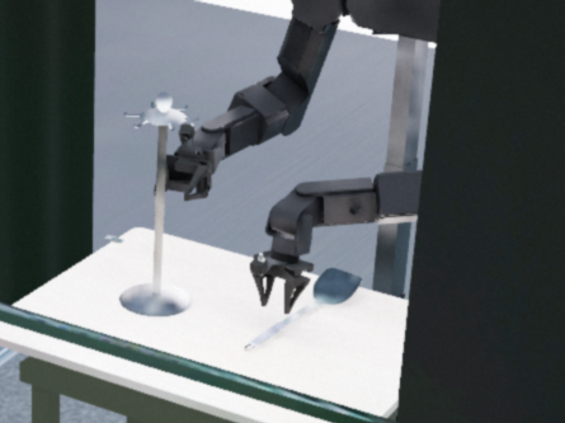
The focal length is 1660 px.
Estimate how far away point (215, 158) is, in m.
3.42
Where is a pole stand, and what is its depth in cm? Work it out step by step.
Location: (136, 301)
Edges: (156, 317), (162, 91)
Apparent size = sqrt((162 - 156)^2 + (317 - 91)^2) = 226 px
Actual size ≈ 45.2 cm
Distance = focal length * actual size / apparent size = 1660 * 45.2 / 226 = 332.0 cm
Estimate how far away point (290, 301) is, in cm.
316.3
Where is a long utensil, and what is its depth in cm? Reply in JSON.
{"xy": [342, 287], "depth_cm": 339.0}
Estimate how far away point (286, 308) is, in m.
3.17
